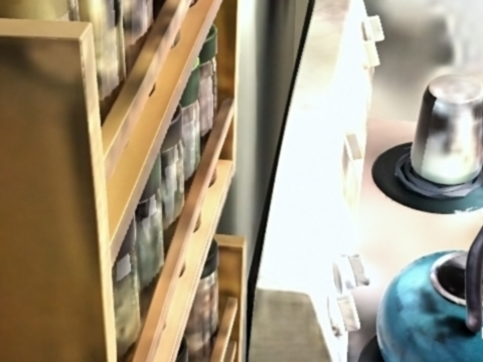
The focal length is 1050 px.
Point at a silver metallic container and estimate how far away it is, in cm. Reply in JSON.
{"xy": [436, 146], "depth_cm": 148.6}
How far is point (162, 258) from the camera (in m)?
0.51
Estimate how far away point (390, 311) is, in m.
1.15
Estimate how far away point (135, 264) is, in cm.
45.0
